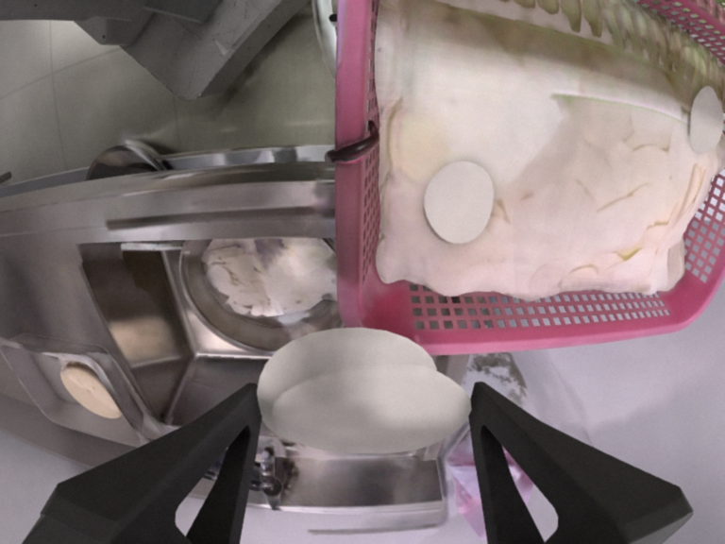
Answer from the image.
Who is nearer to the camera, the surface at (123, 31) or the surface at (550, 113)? the surface at (550, 113)
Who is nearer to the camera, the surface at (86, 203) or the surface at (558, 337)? the surface at (558, 337)
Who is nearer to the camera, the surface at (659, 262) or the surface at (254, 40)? the surface at (659, 262)
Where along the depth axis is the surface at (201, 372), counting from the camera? about 74.0 centimeters
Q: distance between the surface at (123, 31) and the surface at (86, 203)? about 60.3 centimeters
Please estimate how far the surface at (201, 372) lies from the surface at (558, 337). about 74.7 centimeters
